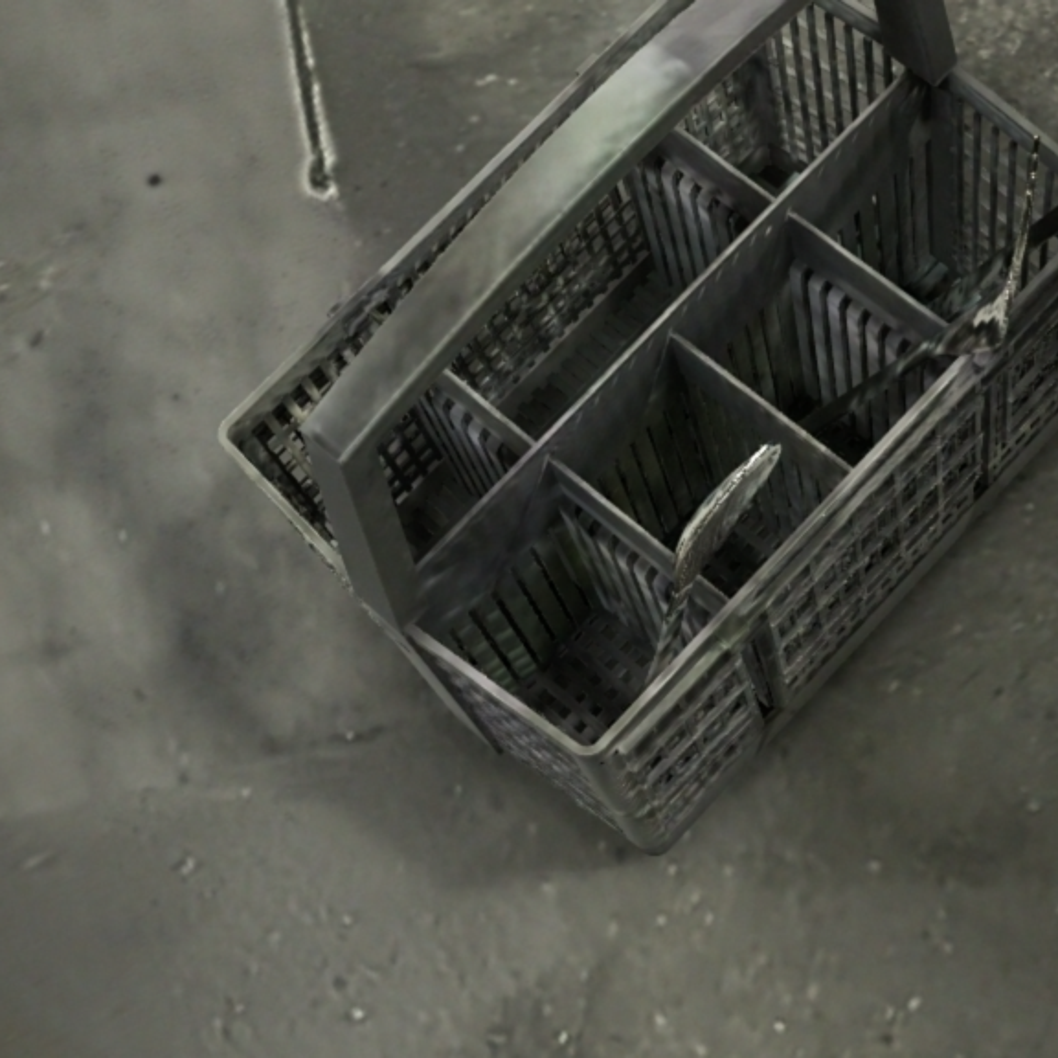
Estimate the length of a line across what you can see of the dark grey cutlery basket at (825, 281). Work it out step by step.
True span ≈ 23.8 cm
Edges: (415, 668), (975, 78)
Span in pixels = √((975 - 415)² + (668 - 78)²) = 813 px
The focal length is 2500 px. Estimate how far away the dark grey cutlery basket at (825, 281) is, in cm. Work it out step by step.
Depth = focal length · true span / span in pixels = 2500 · 23.8 / 813 = 73.2 cm
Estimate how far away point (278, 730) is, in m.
0.788
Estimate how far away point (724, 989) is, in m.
0.741
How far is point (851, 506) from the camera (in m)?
0.673
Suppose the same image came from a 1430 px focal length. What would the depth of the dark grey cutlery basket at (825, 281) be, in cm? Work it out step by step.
Depth = focal length · true span / span in pixels = 1430 · 23.8 / 813 = 41.9 cm
